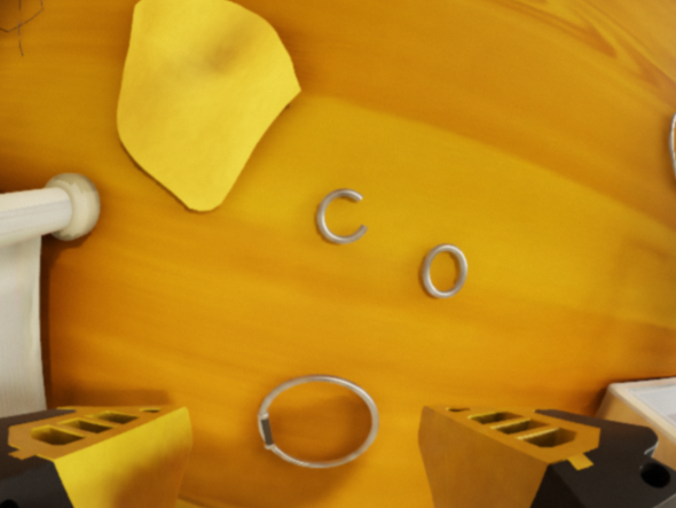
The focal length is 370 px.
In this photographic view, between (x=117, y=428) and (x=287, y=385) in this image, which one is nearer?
(x=117, y=428)

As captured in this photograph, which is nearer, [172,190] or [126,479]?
[126,479]

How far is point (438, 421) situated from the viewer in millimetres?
91

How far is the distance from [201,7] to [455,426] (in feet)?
0.510

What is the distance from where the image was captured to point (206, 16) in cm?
10.8

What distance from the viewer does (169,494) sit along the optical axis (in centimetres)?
7.7

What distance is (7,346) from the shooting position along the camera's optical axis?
0.308 feet

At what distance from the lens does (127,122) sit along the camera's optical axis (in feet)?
0.374

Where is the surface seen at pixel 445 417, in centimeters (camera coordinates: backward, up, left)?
(-8.7, -4.2, -2.8)

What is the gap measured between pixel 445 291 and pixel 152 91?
0.423ft

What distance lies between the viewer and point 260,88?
0.363ft

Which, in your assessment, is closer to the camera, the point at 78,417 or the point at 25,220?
the point at 78,417

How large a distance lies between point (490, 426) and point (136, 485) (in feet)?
0.261

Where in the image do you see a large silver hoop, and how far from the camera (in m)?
[267,429], 0.142 m

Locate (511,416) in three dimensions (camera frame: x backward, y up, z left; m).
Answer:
(-0.079, -0.041, -0.044)

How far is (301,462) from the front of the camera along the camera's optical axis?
0.147 meters

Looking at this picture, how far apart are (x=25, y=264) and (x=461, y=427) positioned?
15.0 centimetres

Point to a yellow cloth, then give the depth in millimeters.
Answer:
(209, 54), 113 millimeters

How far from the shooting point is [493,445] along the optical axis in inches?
2.43

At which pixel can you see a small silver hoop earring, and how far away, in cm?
(456,290), 13.5 cm
